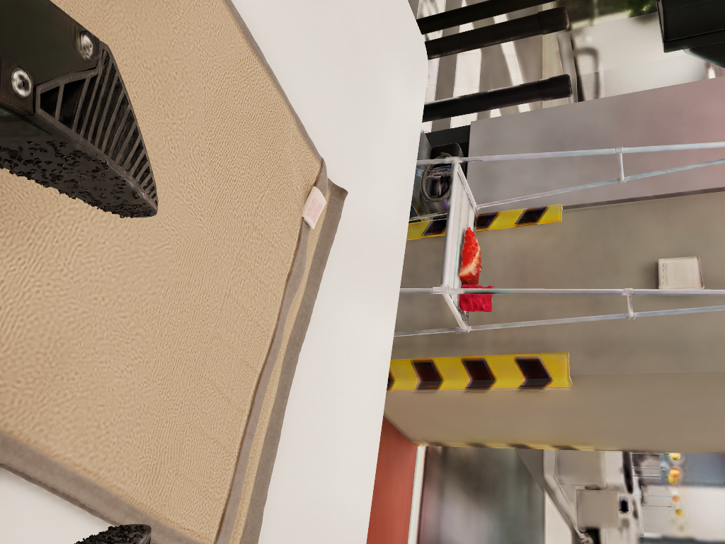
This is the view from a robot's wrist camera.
Question: Depth reading at the rack located at (452, 273)?
Answer: Depth: 84.9 inches.

Question: Give the depth of the spot at (14, 532) relative to the camera.
Answer: The spot at (14, 532) sits about 11.0 inches away.

Question: In terms of depth, which comes first from the camera: the spot at (396, 200) or the spot at (341, 428)?
Answer: Closer: the spot at (341, 428)

Question: How much distance lies between the spot at (170, 166) and the rack located at (452, 273), point to point?
Answer: I get 71.8 inches.

Question: From the camera, how far is the spot at (36, 201)?
Answer: The spot at (36, 201) sits about 11.6 inches away.

